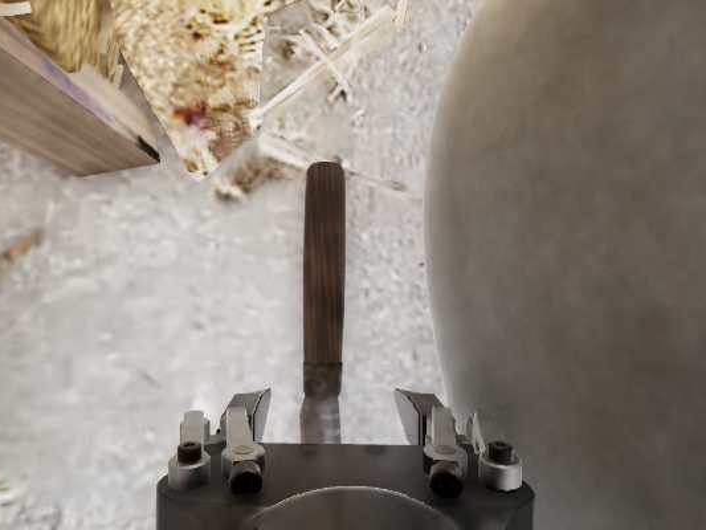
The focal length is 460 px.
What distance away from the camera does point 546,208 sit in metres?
0.142

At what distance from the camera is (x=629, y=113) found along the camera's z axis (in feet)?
0.386

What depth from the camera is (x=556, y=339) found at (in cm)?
14.1

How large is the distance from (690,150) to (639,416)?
0.210 feet

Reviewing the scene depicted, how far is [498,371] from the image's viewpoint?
0.171 metres

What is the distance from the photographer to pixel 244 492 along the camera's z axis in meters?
0.107

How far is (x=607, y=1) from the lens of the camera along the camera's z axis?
0.127 m

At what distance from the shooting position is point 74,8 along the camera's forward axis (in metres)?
0.194

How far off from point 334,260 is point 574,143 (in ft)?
0.531

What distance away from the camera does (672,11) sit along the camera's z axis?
11.1cm

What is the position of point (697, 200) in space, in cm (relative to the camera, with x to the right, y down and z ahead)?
(7.4, -1.4, 10.4)

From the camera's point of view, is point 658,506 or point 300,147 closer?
point 658,506

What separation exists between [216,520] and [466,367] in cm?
12.4

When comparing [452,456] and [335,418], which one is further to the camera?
[335,418]

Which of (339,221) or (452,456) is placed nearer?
(452,456)

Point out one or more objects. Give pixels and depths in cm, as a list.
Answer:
- wooden handled knife (317, 300): 27.0 cm

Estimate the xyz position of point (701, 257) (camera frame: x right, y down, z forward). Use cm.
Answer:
(7.5, -0.2, 10.4)

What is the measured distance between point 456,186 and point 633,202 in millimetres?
84
